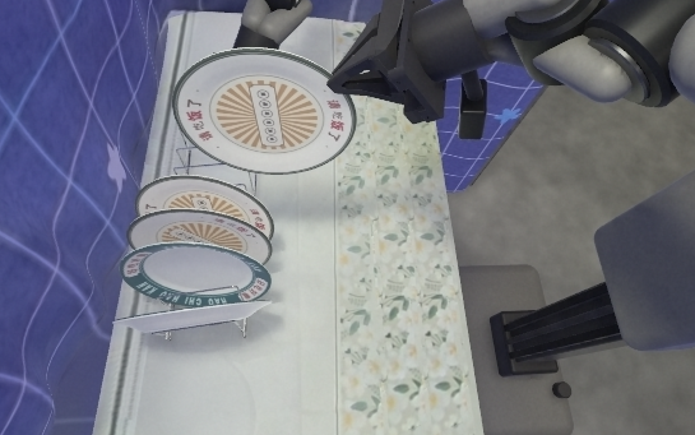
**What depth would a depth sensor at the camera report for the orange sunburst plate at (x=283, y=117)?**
0.456 m

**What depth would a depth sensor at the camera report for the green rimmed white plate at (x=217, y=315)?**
0.501 m

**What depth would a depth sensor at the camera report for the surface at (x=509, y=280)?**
1.298 m

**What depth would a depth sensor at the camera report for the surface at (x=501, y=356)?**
1.168 m

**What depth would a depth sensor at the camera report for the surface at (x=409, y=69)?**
0.319 m

